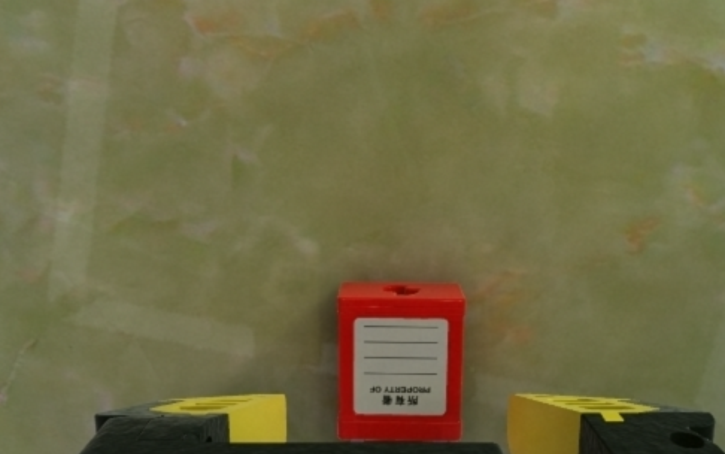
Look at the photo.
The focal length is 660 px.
Question: Judging from the image, how far is the red padlock located at (397, 390) from the surface at (597, 78) in centimetres?
Answer: My estimate is 11.3 cm.

Question: Estimate depth: the surface at (543, 132). In centimetres, please.
Answer: Maybe 20.5 cm.

Question: distance from camera to the red padlock located at (397, 390) in centimetres?
Answer: Maybe 19.9 cm.

Question: For this image, determine the depth of the surface at (227, 159). In centimetres, please.
Answer: The depth is 21.0 cm.

